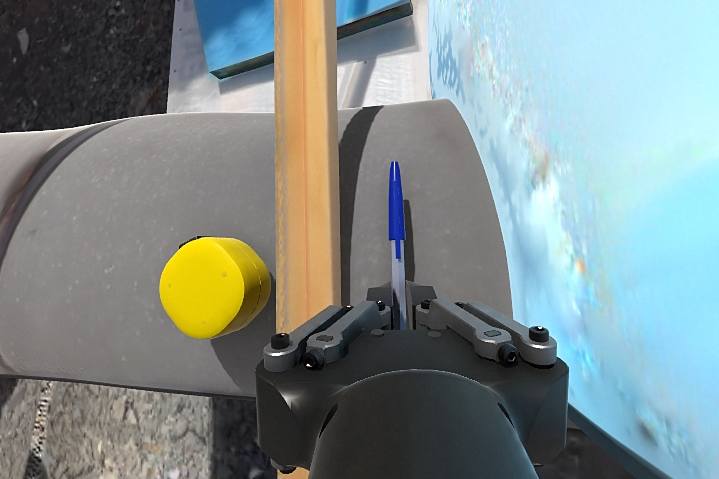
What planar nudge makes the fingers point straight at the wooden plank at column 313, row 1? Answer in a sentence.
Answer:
Centering the claw on the wooden plank at column 313, row 1 means moving it 0.052 m left and 0.170 m up.
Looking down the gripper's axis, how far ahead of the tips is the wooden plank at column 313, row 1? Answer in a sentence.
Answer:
Counting only the direction the gripper points, the wooden plank at column 313, row 1 is ahead of the jaw tips by 0.022 m.
